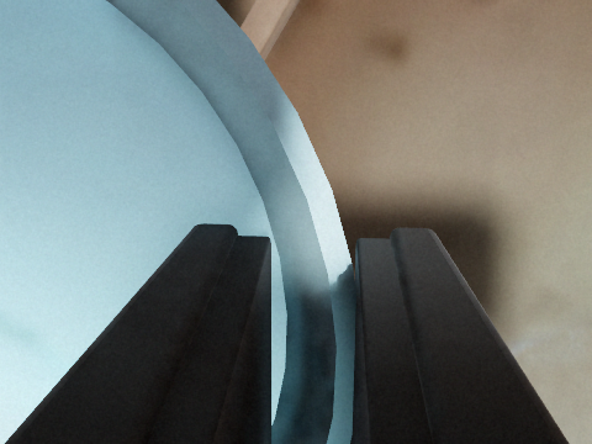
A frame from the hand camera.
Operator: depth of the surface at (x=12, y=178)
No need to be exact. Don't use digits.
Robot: eight centimetres
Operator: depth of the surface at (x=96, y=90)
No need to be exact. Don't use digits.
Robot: seven centimetres
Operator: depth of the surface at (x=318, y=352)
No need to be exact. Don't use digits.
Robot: seven centimetres
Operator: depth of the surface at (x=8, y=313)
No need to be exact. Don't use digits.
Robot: eight centimetres
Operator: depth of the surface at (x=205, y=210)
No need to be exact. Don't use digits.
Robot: seven centimetres
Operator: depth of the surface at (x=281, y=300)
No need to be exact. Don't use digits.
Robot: seven centimetres
